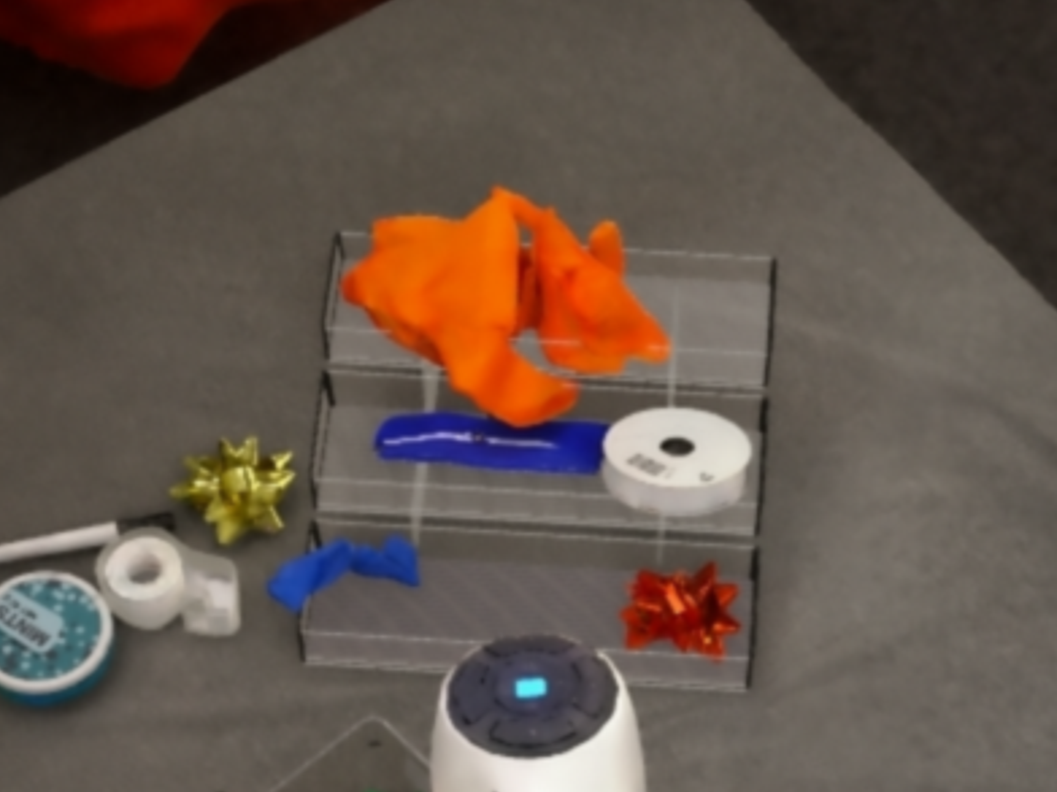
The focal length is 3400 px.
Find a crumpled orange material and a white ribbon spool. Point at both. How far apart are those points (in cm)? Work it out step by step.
Crumpled orange material: at (431, 260), depth ≈ 189.1 cm
White ribbon spool: at (644, 468), depth ≈ 187.6 cm
Gap across the image ≈ 16.6 cm
Depth gap = 189.1 − 187.6 = 1.5 cm
Distance = √(gap across the image² + depth gap²) = √(16.6² + 1.5²) = 16.7 cm
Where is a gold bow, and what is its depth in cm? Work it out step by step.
Pixel: (223, 482)
Edge pixels: (216, 532), (253, 441)
Apparent size = √((253 − 216)² + (532 − 441)²) = 98 px
Actual size ≈ 5.7 cm
Distance from the camera = focal length × actual size ÷ apparent size = 3400 × 5.7 ÷ 98 = 197.8 cm
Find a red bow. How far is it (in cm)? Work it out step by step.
Pixel: (660, 606)
Edge pixels: (624, 609), (726, 609)
Apparent size = 726 − 624 = 102 px
Actual size ≈ 5.7 cm
Distance from the camera = focal length × actual size ÷ apparent size = 3400 × 5.7 ÷ 102 = 190.0 cm
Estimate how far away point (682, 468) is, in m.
1.877
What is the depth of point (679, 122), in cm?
212.9
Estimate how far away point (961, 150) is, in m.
3.058
